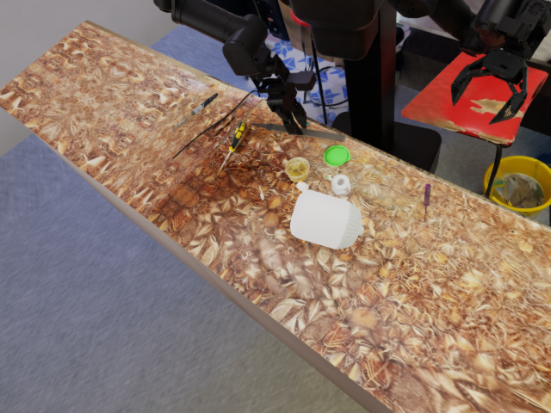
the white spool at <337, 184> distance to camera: 1.148 metres.
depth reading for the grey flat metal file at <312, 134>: 1.279 metres.
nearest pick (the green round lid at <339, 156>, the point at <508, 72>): The point at <508, 72>.
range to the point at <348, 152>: 1.223 metres.
